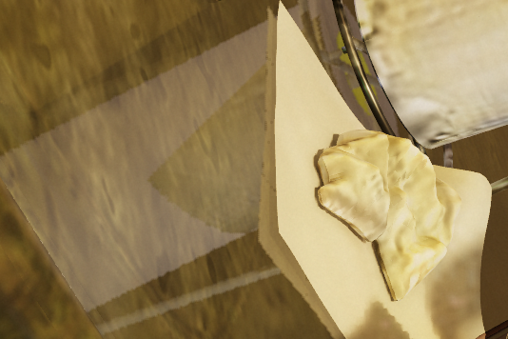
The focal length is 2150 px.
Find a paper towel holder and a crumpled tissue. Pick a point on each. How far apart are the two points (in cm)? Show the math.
Paper towel holder: pixel (352, 43), depth ≈ 95.0 cm
Crumpled tissue: pixel (393, 197), depth ≈ 89.1 cm
Gap in the image plane ≈ 7.1 cm
Depth gap = 95.0 - 89.1 = 5.9 cm
Total distance = √(gap in the image plane² + depth gap²) = √(7.1² + 5.9²) = 9.2 cm
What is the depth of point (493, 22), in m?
0.948
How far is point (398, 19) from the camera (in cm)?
96.5
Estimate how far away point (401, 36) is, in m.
0.963
